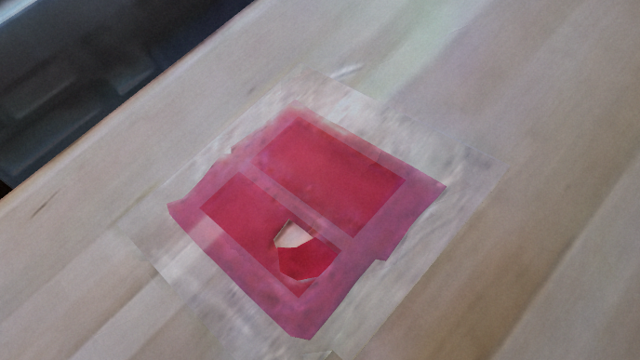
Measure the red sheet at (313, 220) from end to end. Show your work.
Real size ~ 19.7 cm
Opposite edges: (201, 320), (425, 123)
Size in pixels = sqrt((425 - 201)**2 + (320 - 123)**2) = 298 px
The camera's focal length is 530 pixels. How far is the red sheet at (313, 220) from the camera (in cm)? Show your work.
Depth = focal length * real size / size in pixels = 530 * 19.7 / 298 = 35.0 cm
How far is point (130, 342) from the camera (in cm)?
33.0
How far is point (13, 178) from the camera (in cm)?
96.3
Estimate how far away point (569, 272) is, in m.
0.29
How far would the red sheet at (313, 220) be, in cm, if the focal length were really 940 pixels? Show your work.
Depth = focal length * real size / size in pixels = 940 * 19.7 / 298 = 62.1 cm
